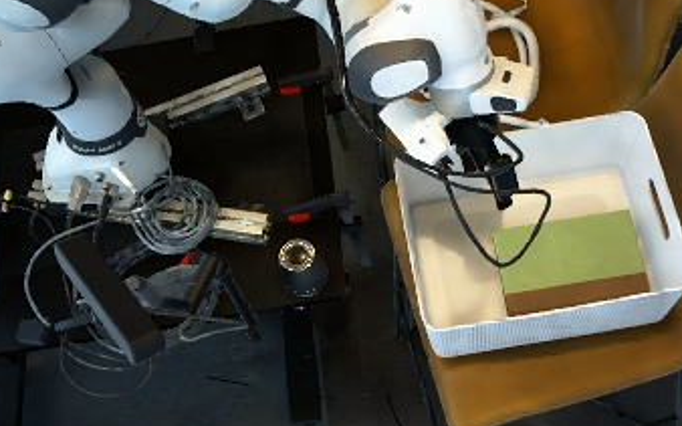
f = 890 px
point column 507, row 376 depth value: 4 ft.
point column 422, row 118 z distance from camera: 4 ft.
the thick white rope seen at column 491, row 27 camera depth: 5 ft.
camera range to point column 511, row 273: 4 ft.
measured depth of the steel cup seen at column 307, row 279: 5 ft.
